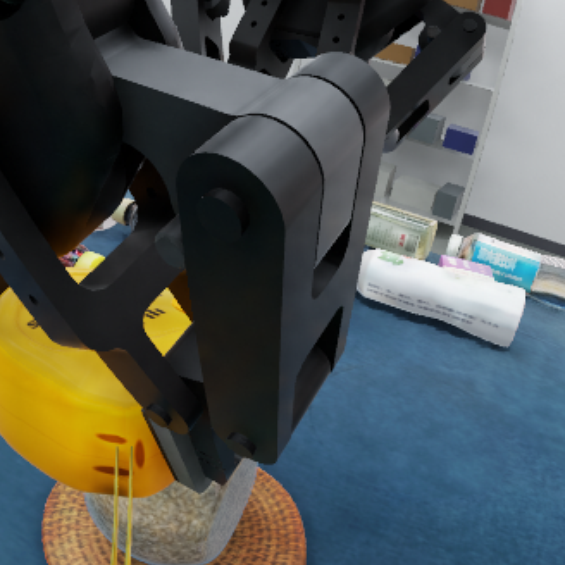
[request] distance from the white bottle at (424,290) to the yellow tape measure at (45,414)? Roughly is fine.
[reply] About 0.53 m.
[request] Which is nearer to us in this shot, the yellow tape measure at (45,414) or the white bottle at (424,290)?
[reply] The yellow tape measure.
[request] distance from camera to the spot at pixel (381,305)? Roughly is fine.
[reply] About 0.64 m.
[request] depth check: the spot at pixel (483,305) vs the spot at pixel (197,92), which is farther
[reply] The spot at pixel (483,305).
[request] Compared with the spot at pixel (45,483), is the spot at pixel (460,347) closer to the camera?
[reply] No.
